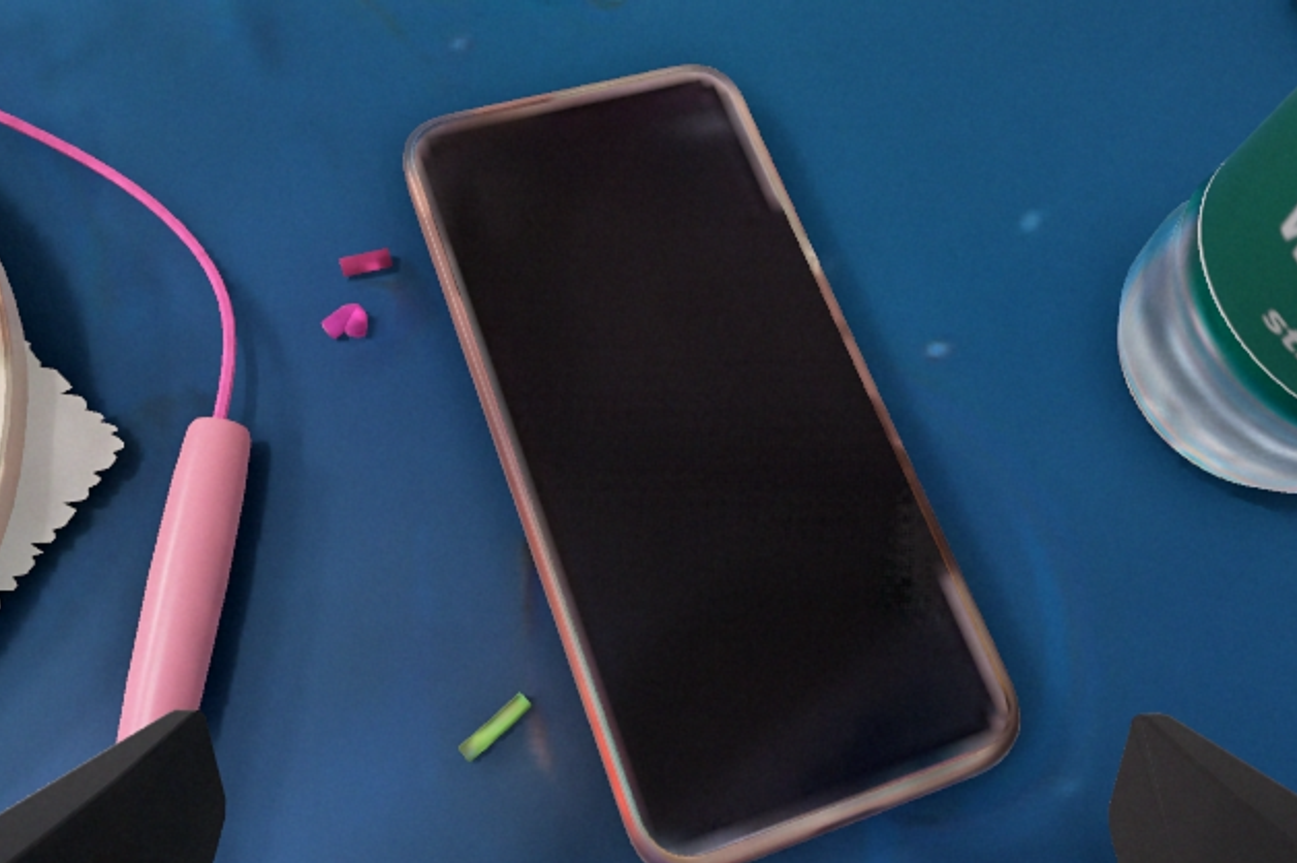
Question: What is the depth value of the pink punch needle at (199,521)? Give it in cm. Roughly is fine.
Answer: 21 centimeters.

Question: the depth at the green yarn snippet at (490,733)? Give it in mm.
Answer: 207 millimeters.

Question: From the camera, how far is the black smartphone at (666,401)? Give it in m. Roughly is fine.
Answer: 0.23 meters.

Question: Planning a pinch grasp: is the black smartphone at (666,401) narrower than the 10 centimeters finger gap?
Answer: Yes.

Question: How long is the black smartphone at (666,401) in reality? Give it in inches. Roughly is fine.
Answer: 6 inches.

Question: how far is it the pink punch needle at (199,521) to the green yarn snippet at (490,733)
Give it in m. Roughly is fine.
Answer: 0.07 meters.

